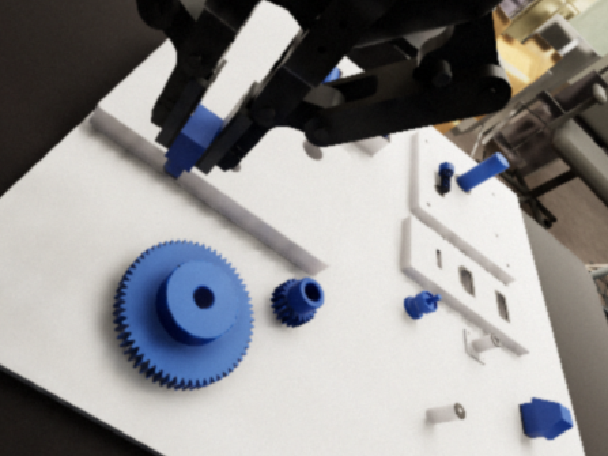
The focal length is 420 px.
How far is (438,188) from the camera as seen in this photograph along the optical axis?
15.24 inches

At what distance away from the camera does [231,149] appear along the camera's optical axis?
156 mm

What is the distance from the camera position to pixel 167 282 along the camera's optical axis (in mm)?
167

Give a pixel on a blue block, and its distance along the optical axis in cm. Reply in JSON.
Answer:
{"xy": [191, 150], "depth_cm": 15.5}

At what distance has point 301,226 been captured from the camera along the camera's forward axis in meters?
0.24

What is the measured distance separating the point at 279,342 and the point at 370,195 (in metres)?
0.15

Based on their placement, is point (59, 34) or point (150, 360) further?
point (59, 34)

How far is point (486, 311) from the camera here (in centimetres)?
33.3

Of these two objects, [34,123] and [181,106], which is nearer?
[181,106]

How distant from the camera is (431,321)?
0.988 ft

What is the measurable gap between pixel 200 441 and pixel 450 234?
10.21 inches

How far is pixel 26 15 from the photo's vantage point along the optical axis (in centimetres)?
20.8

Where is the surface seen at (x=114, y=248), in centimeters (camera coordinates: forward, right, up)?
(17.9, -8.5, -0.8)

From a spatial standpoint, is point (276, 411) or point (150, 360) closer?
point (150, 360)

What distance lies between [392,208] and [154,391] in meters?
0.23

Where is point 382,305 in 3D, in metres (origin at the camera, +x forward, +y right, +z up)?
(0.277, 0.044, -0.044)

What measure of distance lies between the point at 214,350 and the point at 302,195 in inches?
4.35

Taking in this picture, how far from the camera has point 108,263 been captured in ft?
0.57

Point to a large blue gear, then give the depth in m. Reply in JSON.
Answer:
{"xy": [184, 290], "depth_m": 0.170}
